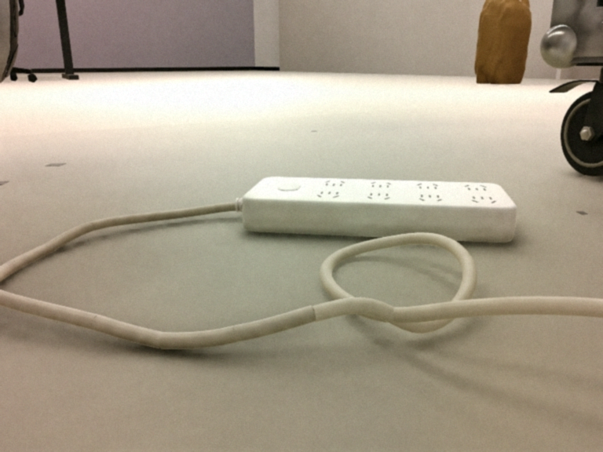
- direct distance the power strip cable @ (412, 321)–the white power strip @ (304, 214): 18.8 centimeters
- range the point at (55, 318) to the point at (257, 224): 19.4 centimeters
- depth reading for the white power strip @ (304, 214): 43.1 centimeters
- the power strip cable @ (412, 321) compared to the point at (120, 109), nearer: the power strip cable @ (412, 321)
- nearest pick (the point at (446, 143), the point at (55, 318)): the point at (55, 318)
